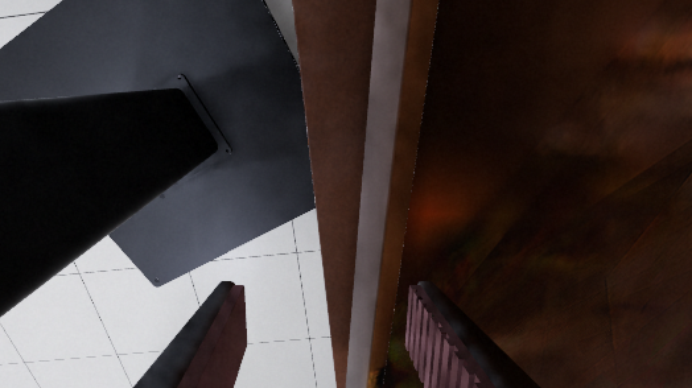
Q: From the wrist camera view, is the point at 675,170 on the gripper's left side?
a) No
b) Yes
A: a) No
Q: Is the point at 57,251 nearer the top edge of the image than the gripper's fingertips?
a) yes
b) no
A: a) yes
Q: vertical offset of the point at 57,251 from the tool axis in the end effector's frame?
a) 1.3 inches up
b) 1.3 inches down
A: b) 1.3 inches down
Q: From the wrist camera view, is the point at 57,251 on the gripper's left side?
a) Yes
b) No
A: a) Yes
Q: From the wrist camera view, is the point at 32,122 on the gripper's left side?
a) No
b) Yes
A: b) Yes
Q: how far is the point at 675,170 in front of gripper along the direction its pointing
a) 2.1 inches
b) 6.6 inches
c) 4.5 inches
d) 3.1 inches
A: c) 4.5 inches
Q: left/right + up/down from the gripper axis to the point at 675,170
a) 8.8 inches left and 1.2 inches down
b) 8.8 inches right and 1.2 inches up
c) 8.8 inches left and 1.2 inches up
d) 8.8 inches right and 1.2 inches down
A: b) 8.8 inches right and 1.2 inches up
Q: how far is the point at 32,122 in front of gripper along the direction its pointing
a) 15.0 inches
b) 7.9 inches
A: b) 7.9 inches
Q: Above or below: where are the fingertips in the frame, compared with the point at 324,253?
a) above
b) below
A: b) below
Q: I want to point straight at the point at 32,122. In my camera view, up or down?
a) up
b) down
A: a) up
